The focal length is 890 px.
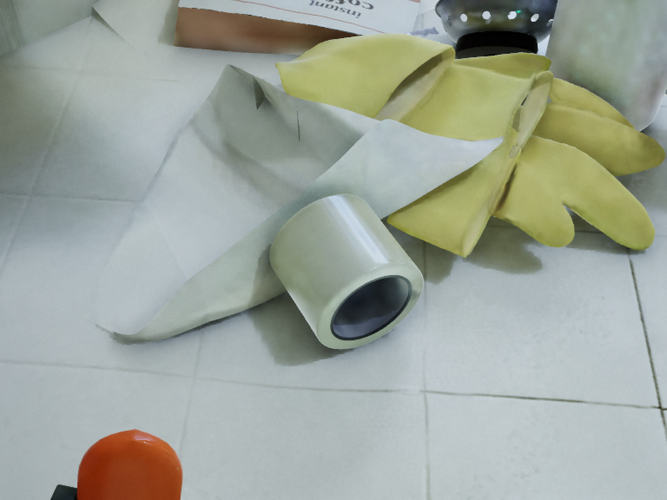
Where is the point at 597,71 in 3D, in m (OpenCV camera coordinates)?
(0.147, -0.099, 0.498)

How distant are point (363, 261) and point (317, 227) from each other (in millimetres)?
30

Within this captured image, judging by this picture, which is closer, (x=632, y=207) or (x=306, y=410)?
(x=306, y=410)

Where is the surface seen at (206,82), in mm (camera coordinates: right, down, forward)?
(-79, -105, 559)

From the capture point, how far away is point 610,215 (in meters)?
0.465

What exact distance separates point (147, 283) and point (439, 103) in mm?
187

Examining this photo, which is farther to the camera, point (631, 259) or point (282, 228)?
point (631, 259)

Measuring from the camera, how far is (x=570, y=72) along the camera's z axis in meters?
0.510

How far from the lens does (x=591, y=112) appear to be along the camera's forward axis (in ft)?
1.594

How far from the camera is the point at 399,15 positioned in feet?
1.957

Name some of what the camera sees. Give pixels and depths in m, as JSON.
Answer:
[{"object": "paper towel", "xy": [185, 271], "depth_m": 0.455}]

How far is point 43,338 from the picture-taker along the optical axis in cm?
43.0

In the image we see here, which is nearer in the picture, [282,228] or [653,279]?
[282,228]

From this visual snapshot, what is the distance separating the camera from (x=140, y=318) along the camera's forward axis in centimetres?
43.8

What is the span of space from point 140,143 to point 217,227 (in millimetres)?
83

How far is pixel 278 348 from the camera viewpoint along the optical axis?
1.410 feet

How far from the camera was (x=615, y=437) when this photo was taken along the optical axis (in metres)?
0.403

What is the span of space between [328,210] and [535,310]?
0.396 ft
